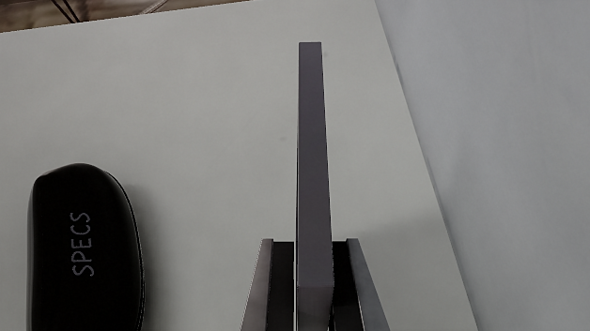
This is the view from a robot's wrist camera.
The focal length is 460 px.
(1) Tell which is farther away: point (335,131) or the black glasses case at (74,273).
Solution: Point (335,131)
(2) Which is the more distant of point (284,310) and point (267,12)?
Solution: Point (267,12)
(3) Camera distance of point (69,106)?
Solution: 45.9 centimeters
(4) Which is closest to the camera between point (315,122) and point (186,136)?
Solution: Point (315,122)
